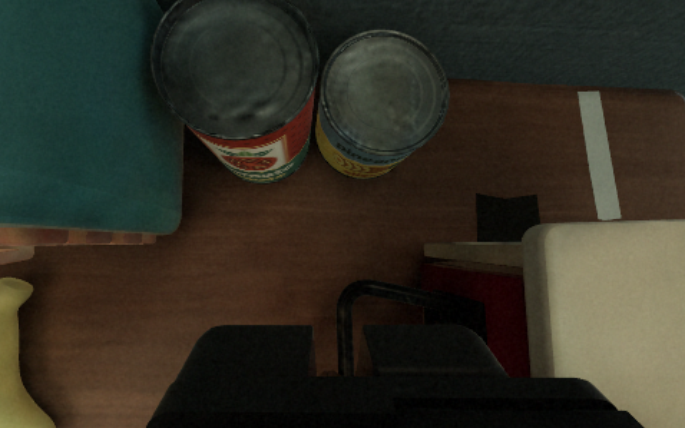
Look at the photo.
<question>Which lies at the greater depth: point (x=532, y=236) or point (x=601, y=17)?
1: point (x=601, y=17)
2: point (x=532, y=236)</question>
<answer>1</answer>
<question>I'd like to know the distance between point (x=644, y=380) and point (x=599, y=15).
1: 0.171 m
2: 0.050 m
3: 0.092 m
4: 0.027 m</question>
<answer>1</answer>
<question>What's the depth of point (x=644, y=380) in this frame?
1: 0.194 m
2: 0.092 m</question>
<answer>2</answer>
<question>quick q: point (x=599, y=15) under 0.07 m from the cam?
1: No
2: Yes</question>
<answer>1</answer>
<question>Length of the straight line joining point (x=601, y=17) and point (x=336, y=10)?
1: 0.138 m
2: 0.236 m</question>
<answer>1</answer>
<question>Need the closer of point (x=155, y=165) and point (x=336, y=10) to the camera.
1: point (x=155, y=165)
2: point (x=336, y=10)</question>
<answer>1</answer>
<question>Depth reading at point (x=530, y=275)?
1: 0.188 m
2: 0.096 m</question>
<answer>2</answer>
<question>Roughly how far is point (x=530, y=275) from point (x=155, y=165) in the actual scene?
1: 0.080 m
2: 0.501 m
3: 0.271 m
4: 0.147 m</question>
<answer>4</answer>
